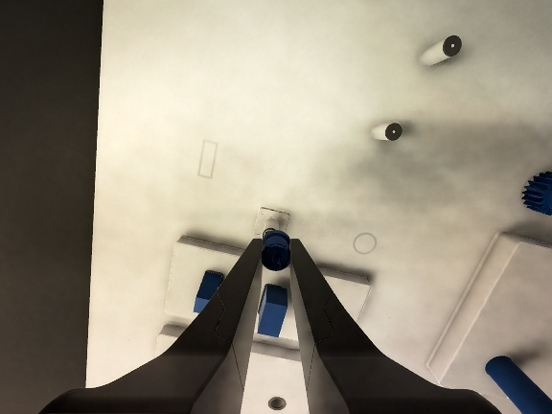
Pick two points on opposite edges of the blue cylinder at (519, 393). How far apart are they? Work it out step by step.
True size ≈ 1.6 cm
Edge pixels: (511, 402), (532, 381)
Size in the image = √((532 − 511)² + (402 − 381)²) = 30 px
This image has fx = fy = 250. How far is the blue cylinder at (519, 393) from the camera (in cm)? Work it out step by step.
Distance = focal length × true size / size in the image = 250 × 1.6 / 30 = 13.3 cm
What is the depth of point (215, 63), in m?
0.124
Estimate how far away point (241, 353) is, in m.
0.080
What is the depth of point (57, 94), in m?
0.133
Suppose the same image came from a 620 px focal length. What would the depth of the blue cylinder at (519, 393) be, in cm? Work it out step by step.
Distance = focal length × true size / size in the image = 620 × 1.6 / 30 = 33.1 cm
